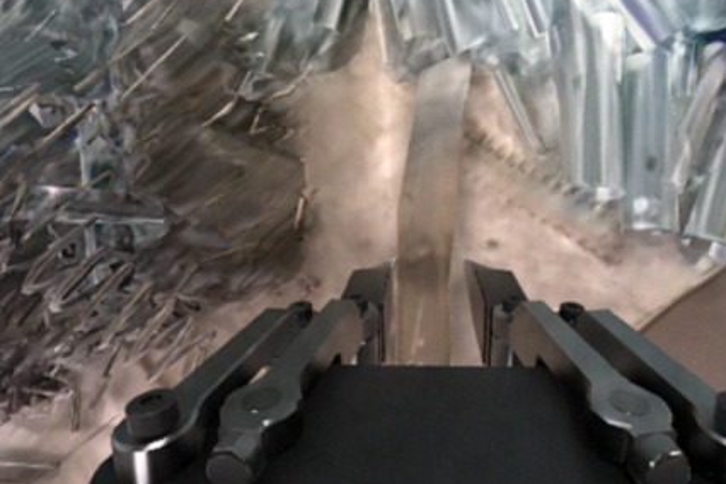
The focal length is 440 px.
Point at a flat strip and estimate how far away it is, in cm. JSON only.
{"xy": [438, 125], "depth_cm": 18.3}
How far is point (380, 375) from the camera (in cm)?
7.9
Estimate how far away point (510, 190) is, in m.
0.186
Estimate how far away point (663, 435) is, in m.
0.056
